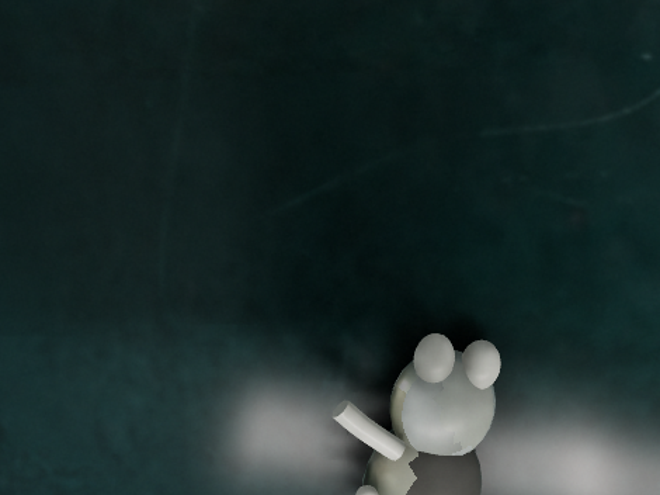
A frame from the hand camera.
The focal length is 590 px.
camera depth of point x=212, y=405 (inches):
5.7
camera depth of point x=31, y=321 (inches):
5.7
point x=205, y=346 distance to camera (inches):
5.6
point x=343, y=166 distance from point x=205, y=346 (inches):
2.1
